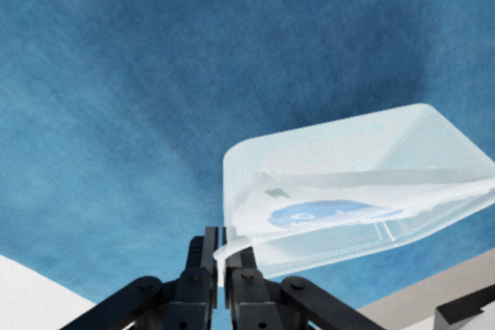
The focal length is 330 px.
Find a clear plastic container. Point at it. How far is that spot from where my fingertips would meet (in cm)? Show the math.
Where the fingertips would meet: pixel (220, 249), depth ≈ 16.4 cm
Clear plastic container: pixel (392, 176), depth ≈ 14.0 cm
Forward = object depth - fingertip depth = 14.0 - 16.4 = -2.4 cm
Right of the fingertips ≈ 7.4 cm
Down from the fingertips ≈ -3.6 cm
Total distance = √(forward² + right² + down²) = √((-2.4)² + 7.4² + (-3.6)²) = 8.6 cm
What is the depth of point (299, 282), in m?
0.119
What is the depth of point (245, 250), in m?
0.151
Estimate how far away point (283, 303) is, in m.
0.119
